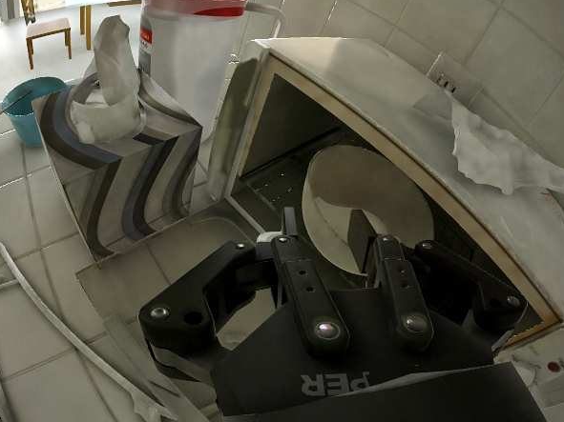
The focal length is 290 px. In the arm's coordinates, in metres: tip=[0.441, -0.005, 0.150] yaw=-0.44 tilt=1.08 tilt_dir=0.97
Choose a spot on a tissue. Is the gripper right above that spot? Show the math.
Tissue: at (90, 122)
Where the gripper would land: (268, 287)
Error right in the image ≈ -0.160 m
Error up in the image ≈ 0.039 m
Image right, in the arm's axes = (cos(yaw), sin(yaw)) = (cos(-0.44), sin(-0.44)) = (0.905, -0.426)
Image up, in the arm's axes = (-sin(yaw), cos(yaw)) = (0.426, 0.905)
Move = error right × image right + error up × image up = -0.160 × (0.905, -0.426) + 0.039 × (0.426, 0.905) = (-0.128, 0.103) m
Target = tip + move = (0.441, -0.005) + (-0.128, 0.103) = (0.313, 0.098) m
Length of the move = √((-0.128)² + 0.103²) = 0.164 m
Lined up (within 0.02 m)? 0.164 ≥ 0.02, so no
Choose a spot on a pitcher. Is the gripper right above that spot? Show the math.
Pitcher: at (191, 59)
Where the gripper would land: (268, 287)
Error right in the image ≈ -0.123 m
Error up in the image ≈ 0.182 m
Image right, in the arm's axes = (cos(yaw), sin(yaw)) = (cos(-0.44), sin(-0.44)) = (0.905, -0.426)
Image up, in the arm's axes = (-sin(yaw), cos(yaw)) = (0.426, 0.905)
Move = error right × image right + error up × image up = -0.123 × (0.905, -0.426) + 0.182 × (0.426, 0.905) = (-0.034, 0.217) m
Target = tip + move = (0.441, -0.005) + (-0.034, 0.217) = (0.407, 0.212) m
Length of the move = √((-0.034)² + 0.217²) = 0.220 m
Lined up (within 0.02 m)? 0.220 ≥ 0.02, so no
